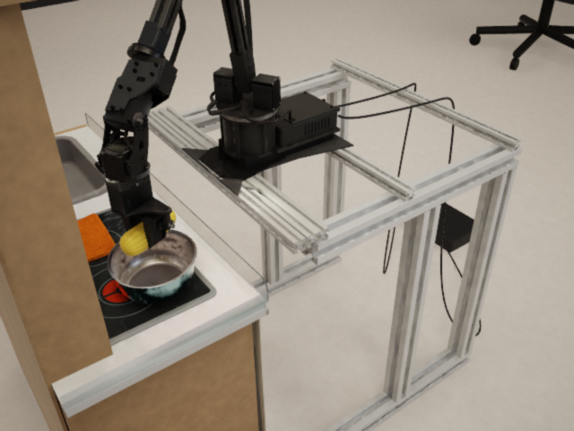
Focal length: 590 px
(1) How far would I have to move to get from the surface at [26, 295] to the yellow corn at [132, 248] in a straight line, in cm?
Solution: 15.5
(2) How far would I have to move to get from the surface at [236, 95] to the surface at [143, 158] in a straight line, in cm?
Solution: 29.3
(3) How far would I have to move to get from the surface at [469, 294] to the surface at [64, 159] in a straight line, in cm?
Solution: 86.8
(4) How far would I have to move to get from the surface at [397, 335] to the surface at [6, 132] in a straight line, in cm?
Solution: 84.5
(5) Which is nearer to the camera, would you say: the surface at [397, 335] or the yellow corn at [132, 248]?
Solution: yellow corn at [132, 248]
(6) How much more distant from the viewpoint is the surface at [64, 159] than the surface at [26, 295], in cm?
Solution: 57.5
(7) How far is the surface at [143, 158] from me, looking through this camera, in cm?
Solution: 67.3
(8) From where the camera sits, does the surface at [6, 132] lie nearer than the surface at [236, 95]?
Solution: yes
